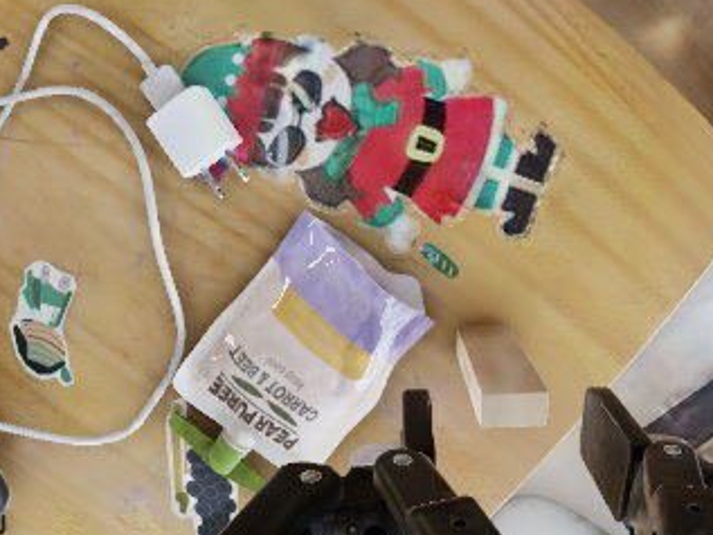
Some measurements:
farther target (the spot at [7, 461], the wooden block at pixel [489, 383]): the spot at [7, 461]
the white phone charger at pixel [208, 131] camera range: 23.8 cm
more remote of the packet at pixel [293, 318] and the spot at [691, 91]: the spot at [691, 91]
